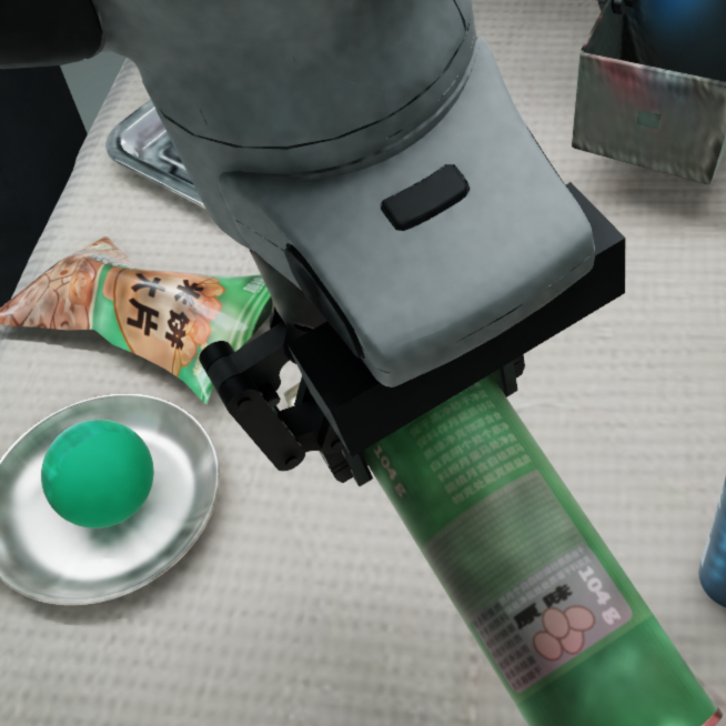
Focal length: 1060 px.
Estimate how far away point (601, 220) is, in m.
0.284
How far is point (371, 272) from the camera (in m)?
0.250
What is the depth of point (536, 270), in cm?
25.3
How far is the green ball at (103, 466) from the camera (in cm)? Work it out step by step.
Real span ~ 6.1 cm
Edge pixels: (57, 513), (136, 434)
Apparent span = sqrt((136 - 57)**2 + (513 - 434)**2) = 112 px
Distance = focal length * real span / apparent span = 1060 * 6.1 / 112 = 57.7 cm
